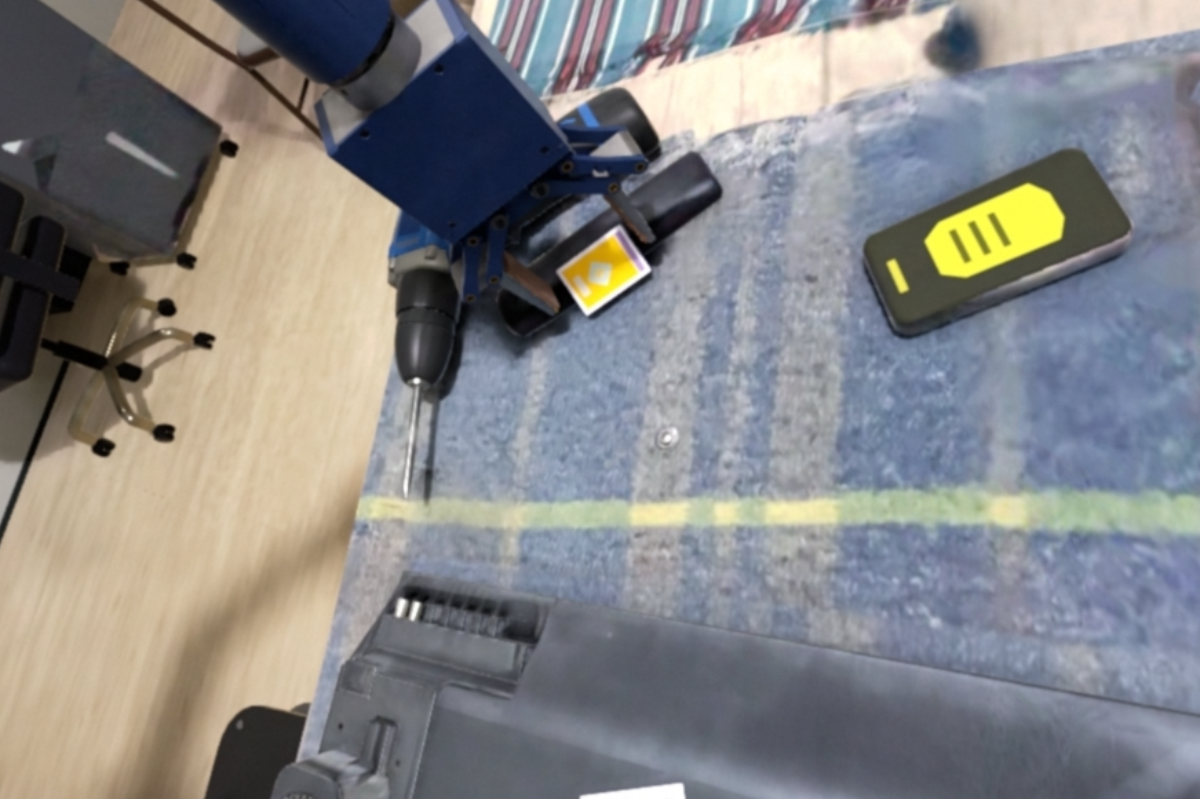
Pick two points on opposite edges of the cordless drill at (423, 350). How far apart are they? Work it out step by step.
Actual size ~ 3.9 cm
Edges: (394, 353), (451, 348)
Size in the image = sqrt((451 - 394)**2 + (353 - 348)**2) = 57 px
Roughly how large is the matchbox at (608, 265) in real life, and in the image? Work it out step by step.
Actual size ~ 5.2 cm
Edges: (571, 292), (636, 247)
Size in the image = sqrt((636 - 571)**2 + (292 - 247)**2) = 79 px
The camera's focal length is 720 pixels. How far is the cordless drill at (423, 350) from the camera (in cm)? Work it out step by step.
Distance from the camera = focal length * actual size / size in the image = 720 * 3.9 / 57 = 49.3 cm
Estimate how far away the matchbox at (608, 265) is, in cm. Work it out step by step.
Distance from the camera = focal length * actual size / size in the image = 720 * 5.2 / 79 = 47.4 cm
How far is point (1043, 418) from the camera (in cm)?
35.1
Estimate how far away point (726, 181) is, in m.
0.48
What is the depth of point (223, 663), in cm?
167.8
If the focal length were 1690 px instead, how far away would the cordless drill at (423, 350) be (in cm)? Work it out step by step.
Distance from the camera = focal length * actual size / size in the image = 1690 * 3.9 / 57 = 115.6 cm
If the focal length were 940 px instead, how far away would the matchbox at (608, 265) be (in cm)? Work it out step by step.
Distance from the camera = focal length * actual size / size in the image = 940 * 5.2 / 79 = 61.9 cm
